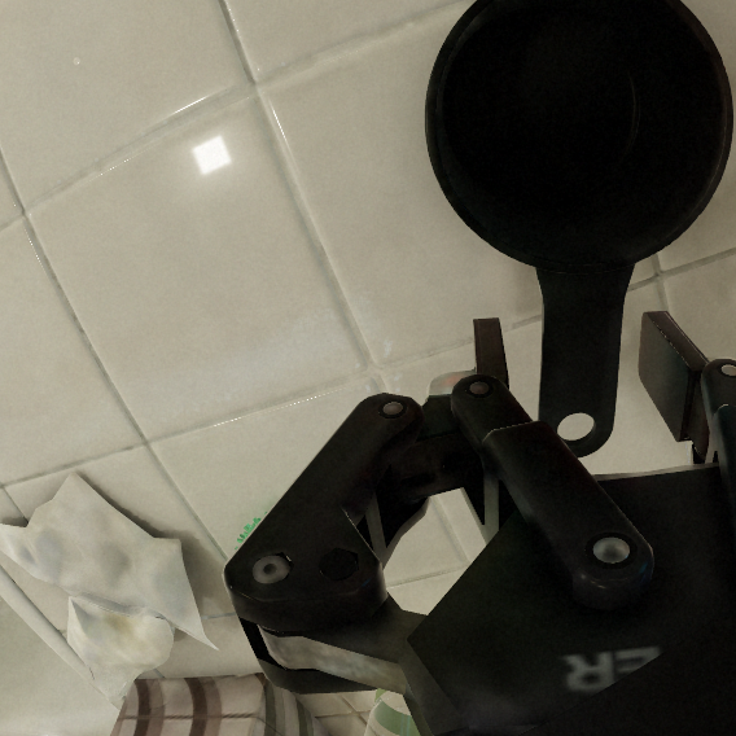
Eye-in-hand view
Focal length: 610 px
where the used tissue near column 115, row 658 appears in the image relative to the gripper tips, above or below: below
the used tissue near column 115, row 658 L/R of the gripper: left
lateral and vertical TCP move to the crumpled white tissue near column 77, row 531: left: 21.7 cm / down: 11.7 cm
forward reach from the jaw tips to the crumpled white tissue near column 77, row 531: 2.9 cm
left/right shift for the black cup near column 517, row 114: left: 1.2 cm
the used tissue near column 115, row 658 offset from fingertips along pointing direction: 1.8 cm
